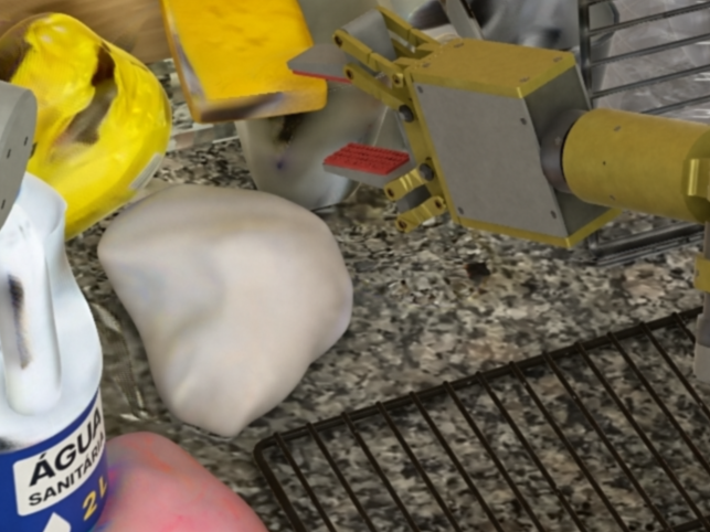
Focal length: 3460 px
(1) Estimate, in the real 3D scene, the distance from the black wire rack at [297, 522] to the large yellow sponge at [235, 39]. Reply in plain English.
Solution: I'd say 0.9 ft.
(2) Estimate, in the real 3D scene, the distance from the spot at [251, 339] to the spot at [1, 518]. Reply in plain English.
Solution: I'd say 0.7 ft.
(3) Estimate, in the real 3D scene, the distance from the spot at [200, 427] to the spot at [53, 368]. Reply in plain English.
Solution: I'd say 0.7 ft.
(4) Estimate, in the real 3D scene, the distance from the spot at [77, 201] to the spot at [473, 169]. Reply in plain English.
Solution: I'd say 1.0 ft.
(5) What's the distance to the black wire rack at [297, 522] from the camera position? Reply in plain English.
Solution: 6.1 ft.
(6) Range to the large yellow sponge at [235, 39]? Reply in plain English.
Solution: The depth is 6.4 ft.
